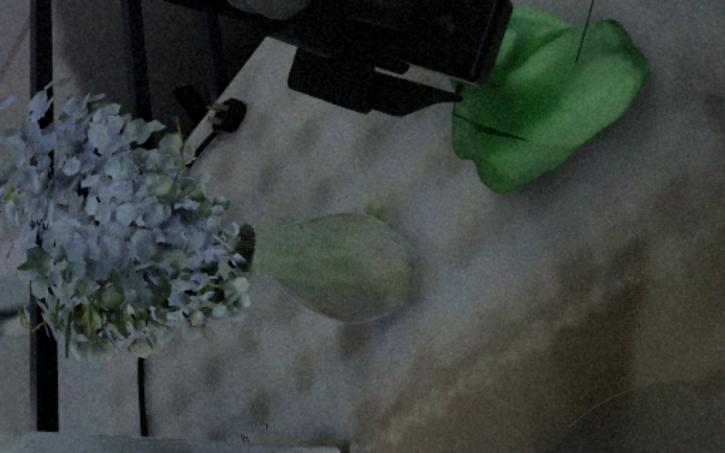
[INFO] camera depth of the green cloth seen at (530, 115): 53.2 cm.
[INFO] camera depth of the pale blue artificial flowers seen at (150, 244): 47.5 cm.
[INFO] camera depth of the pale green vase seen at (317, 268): 63.4 cm.
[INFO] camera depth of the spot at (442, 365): 64.1 cm.
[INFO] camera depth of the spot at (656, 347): 50.3 cm.
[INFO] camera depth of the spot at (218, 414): 88.5 cm.
